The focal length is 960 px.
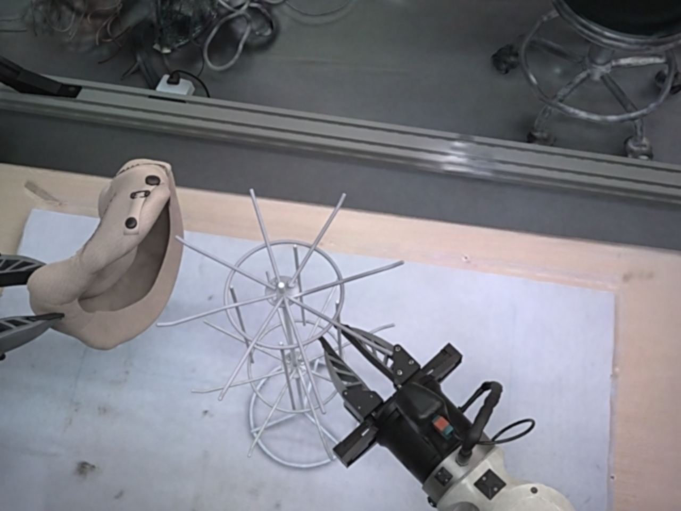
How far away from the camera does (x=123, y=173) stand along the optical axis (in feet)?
2.76

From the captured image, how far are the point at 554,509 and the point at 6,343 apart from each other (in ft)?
1.64

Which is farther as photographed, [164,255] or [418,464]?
[164,255]

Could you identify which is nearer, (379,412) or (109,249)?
(109,249)

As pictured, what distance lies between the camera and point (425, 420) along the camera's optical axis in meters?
0.79

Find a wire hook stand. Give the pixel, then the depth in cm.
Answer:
(278, 286), 80.4 cm

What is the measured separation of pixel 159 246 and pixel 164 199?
237 millimetres

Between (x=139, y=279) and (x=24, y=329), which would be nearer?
(x=24, y=329)

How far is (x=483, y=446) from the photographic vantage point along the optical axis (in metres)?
0.83

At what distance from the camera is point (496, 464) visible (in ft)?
2.69

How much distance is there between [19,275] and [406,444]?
39.3 cm

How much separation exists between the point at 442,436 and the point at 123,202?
0.34 metres

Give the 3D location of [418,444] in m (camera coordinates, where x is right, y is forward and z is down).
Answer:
(0.068, 0.835, 0.164)

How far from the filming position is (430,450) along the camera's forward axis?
2.725 feet

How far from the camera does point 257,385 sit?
3.910 feet

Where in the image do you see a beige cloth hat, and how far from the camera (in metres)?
(143,233), 0.803 metres

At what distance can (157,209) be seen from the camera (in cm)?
81.1

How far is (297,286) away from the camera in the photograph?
81.7 centimetres

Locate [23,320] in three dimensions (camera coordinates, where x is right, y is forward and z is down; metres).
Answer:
(-0.287, 0.870, 0.059)
